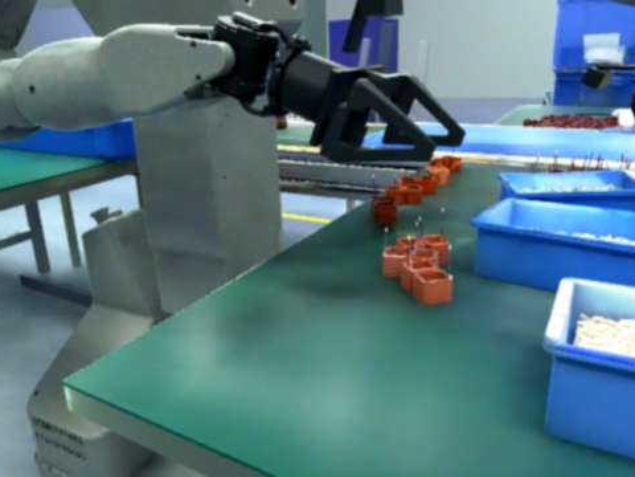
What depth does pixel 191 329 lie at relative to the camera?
46.9cm

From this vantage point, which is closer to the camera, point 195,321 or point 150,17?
point 195,321

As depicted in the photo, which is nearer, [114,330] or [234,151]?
[234,151]

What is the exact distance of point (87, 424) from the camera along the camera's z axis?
36.72 inches

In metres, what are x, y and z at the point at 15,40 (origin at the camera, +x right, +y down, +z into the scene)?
(-0.415, -0.271, 0.749)

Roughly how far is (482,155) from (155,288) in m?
0.674

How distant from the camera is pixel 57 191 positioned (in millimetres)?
1081

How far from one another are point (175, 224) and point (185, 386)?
1.706 feet

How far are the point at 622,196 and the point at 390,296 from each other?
30.7cm

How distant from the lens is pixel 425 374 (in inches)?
15.72

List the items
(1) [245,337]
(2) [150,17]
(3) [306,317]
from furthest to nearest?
(2) [150,17], (3) [306,317], (1) [245,337]

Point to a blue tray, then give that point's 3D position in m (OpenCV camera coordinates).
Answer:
(556, 256), at (0.212, 0.016, 0.510)

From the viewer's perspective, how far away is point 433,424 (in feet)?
1.139

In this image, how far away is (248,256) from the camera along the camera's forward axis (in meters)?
0.916

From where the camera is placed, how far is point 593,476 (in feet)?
1.001

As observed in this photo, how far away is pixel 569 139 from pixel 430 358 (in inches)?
38.11

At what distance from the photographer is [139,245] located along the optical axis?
1.058 m

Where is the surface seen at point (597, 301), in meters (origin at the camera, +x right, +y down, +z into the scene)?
(0.190, 0.043, 0.392)
